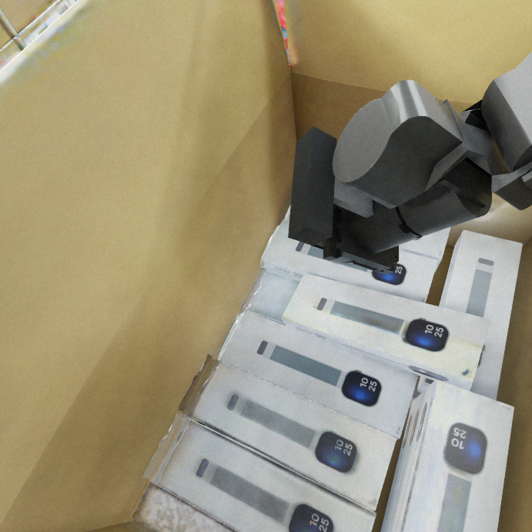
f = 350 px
For my lab report, what is the width of the white watch box at (260, 406)? Report lengths in cm. Digits only.
Answer: 7.6
What is the maximum extent of the white watch box at (260, 406)? Report lengths in cm. Digits only.
Answer: 24.6
